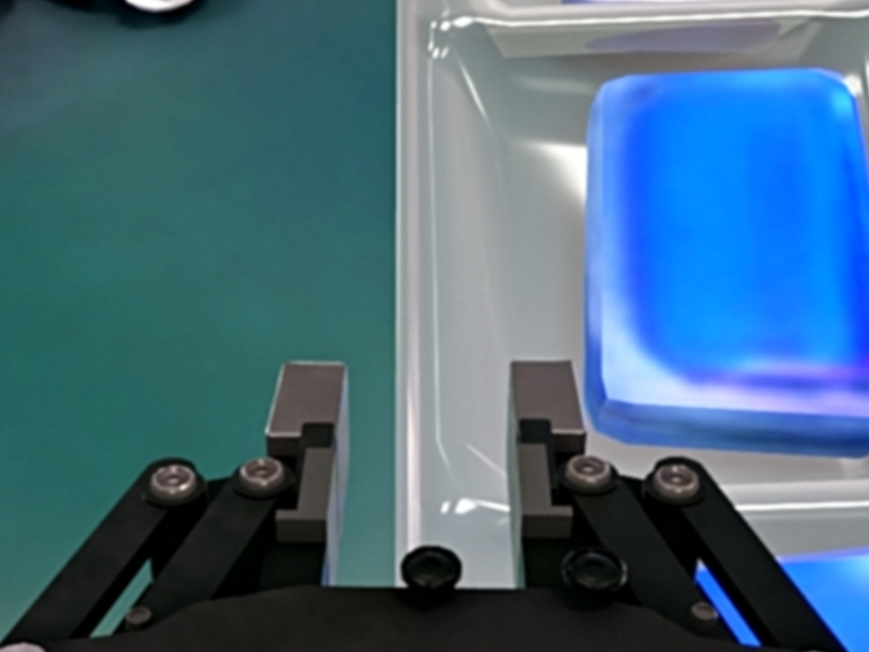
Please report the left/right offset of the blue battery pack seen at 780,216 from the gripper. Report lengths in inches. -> The side offset from the fingertips to the blue battery pack seen at 780,216 works out to 2.5 in right.
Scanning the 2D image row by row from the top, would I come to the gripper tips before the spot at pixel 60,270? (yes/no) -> No.
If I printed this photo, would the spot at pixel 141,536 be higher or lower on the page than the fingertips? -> In the photo, the spot at pixel 141,536 appears lower than the fingertips.
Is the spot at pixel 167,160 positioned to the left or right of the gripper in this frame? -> In the photo, the spot at pixel 167,160 is found to the left of the gripper.
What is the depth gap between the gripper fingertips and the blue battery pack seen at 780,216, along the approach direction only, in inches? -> Ignoring sideways offset, the blue battery pack seen at 780,216 is ahead of the fingertips along the approach axis by 2.7 in.
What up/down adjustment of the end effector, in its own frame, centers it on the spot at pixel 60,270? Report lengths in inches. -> The TCP, moving up or down in the gripper's frame to center on the spot at pixel 60,270, needs to go 0.9 in down.
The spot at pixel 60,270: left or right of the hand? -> Relative to the gripper, the spot at pixel 60,270 is on the left.
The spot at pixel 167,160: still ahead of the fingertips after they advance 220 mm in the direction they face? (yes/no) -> No.
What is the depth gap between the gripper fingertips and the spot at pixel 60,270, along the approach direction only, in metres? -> Depth-wise, along the approach, the spot at pixel 60,270 lies in front of the fingers by 0.084 m.
